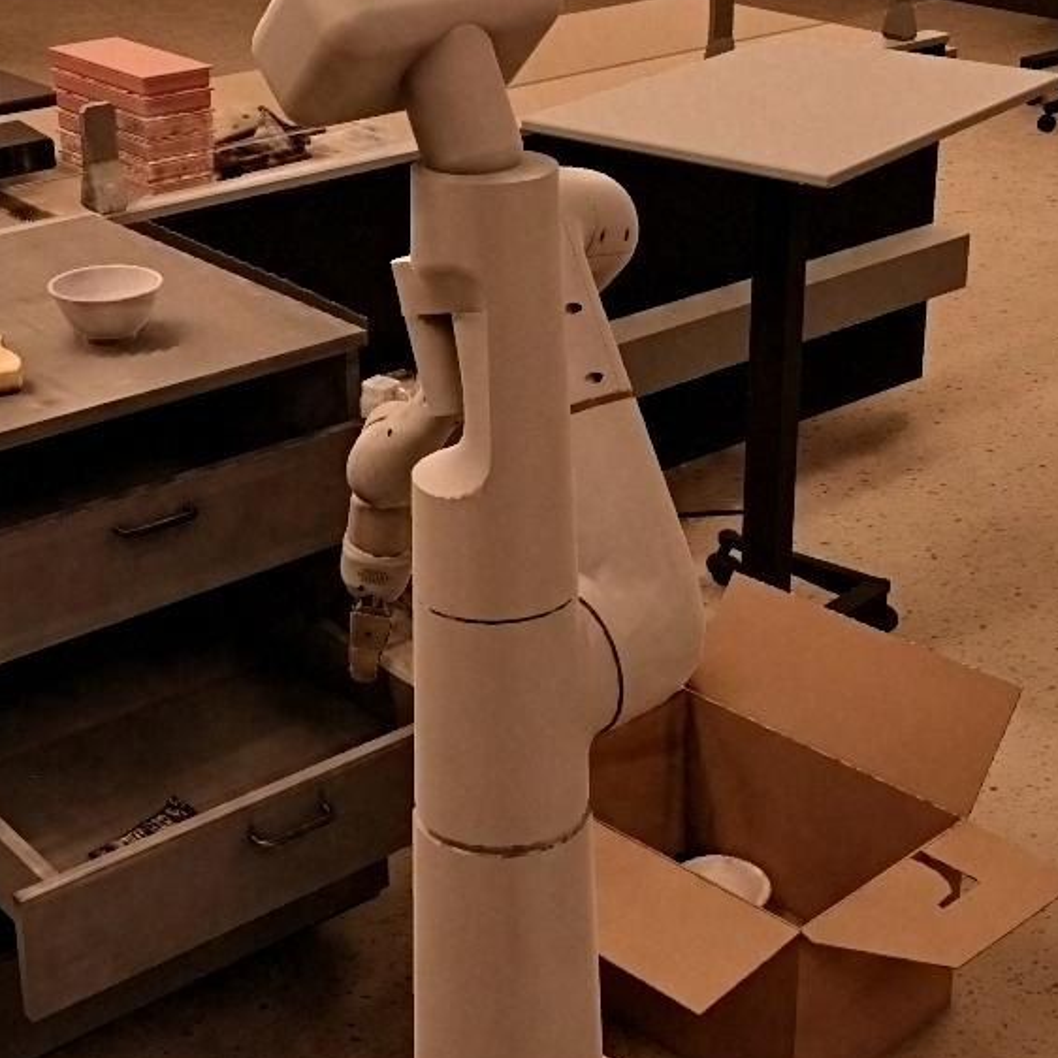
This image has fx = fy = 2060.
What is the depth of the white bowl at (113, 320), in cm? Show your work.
Actual span ≈ 10.8 cm
Opposite edges: (56, 305), (154, 305)
Span in pixels = 154 − 56 = 98 px
Distance from the camera = focal length × actual span ÷ span in pixels = 2060 × 10.8 ÷ 98 = 227.0 cm
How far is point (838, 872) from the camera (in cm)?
267.3
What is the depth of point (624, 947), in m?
2.284
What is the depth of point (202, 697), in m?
2.542
